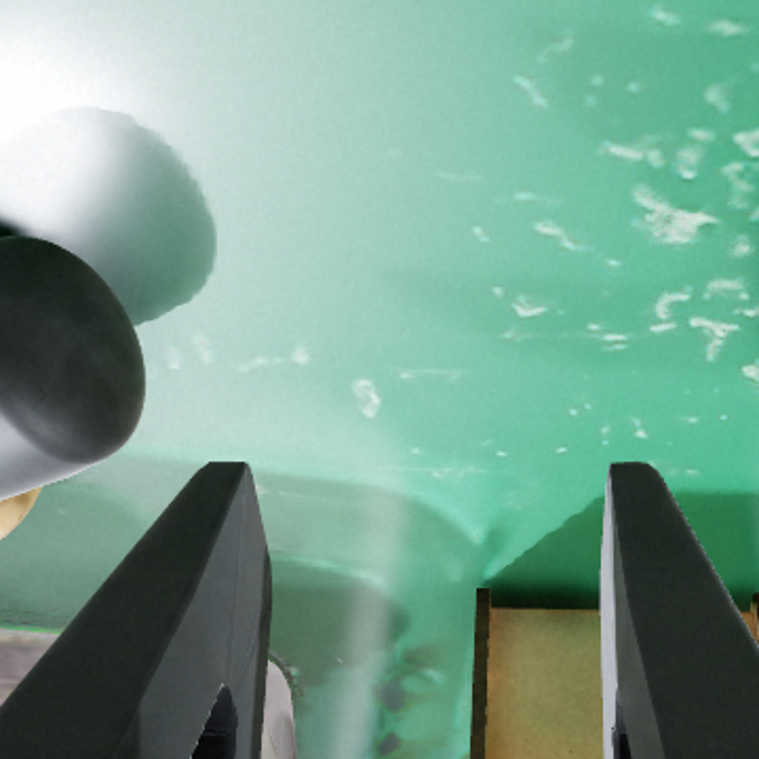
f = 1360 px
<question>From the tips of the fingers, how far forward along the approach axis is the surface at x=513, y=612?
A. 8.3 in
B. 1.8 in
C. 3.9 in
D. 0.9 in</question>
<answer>C</answer>
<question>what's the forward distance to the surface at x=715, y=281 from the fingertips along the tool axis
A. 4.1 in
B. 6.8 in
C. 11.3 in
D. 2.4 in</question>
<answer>A</answer>
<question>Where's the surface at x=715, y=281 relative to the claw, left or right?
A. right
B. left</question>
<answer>A</answer>
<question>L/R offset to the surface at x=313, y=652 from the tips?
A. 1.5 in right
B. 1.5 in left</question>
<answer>B</answer>
